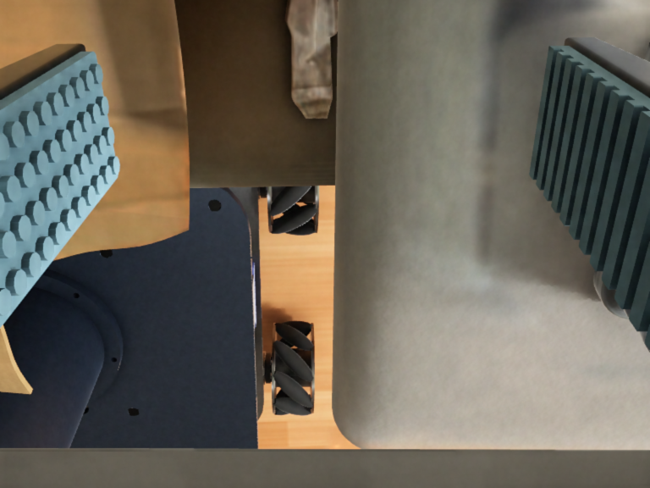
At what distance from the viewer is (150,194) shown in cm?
32.1

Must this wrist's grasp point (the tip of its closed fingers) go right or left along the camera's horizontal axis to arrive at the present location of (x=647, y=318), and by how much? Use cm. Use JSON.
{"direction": "right", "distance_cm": 3.5}

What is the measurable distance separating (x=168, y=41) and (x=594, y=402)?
23.7 cm

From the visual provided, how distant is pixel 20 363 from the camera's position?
0.547 meters

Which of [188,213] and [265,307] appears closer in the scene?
[188,213]

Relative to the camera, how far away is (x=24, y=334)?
57.4 centimetres

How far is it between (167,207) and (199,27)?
127 millimetres

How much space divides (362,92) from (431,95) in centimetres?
2.0

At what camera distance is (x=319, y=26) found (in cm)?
37.3

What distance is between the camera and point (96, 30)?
0.279 m

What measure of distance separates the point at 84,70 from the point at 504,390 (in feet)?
0.589

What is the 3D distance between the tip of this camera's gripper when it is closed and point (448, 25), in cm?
6.7

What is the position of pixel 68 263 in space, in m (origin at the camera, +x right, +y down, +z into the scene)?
(-0.259, 0.019, 0.632)

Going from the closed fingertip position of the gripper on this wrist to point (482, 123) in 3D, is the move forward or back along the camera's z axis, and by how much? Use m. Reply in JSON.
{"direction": "forward", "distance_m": 0.062}

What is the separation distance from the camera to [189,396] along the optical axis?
0.728m

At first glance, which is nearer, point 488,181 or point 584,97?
point 584,97

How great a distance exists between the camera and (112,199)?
31.5 centimetres

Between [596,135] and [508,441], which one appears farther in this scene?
[508,441]

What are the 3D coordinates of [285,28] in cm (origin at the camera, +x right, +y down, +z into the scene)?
(-2.4, -13.3, 38.5)

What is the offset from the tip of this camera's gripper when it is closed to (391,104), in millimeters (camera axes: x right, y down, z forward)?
(19, -13, 62)

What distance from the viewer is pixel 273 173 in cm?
43.5

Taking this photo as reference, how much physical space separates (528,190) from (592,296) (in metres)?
0.045

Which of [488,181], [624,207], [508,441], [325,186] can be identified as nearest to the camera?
[624,207]

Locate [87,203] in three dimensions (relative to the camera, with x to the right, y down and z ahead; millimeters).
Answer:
(-36, -6, 96)

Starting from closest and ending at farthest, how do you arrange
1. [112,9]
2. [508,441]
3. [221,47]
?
[508,441], [112,9], [221,47]

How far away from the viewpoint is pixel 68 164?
0.294 feet

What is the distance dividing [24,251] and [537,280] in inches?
6.32
